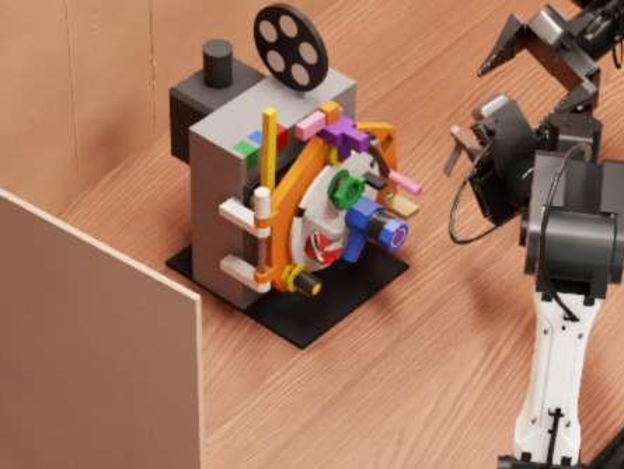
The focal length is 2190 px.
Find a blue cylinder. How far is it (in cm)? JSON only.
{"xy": [386, 229], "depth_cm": 245.8}
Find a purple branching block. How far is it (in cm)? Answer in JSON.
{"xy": [347, 132], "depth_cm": 237.0}
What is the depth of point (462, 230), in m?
2.646
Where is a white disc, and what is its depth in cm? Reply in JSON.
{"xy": [359, 179], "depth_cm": 243.4}
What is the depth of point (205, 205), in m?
2.450
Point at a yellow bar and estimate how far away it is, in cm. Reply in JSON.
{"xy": [269, 141], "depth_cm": 233.1}
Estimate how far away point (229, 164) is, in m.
2.380
